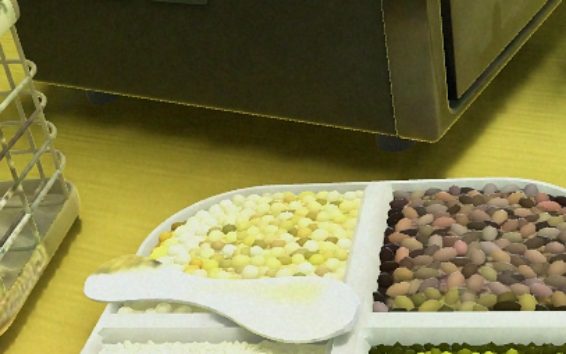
> What's the range from the camera to the white scoop at pixel [260, 301]? Report lengths in meters.
0.290
> Need depth of point [120, 17] from the camera. Report lengths in meters.
0.423
> Of point [212, 47] and point [559, 232], which one is farther from the camera?
point [212, 47]
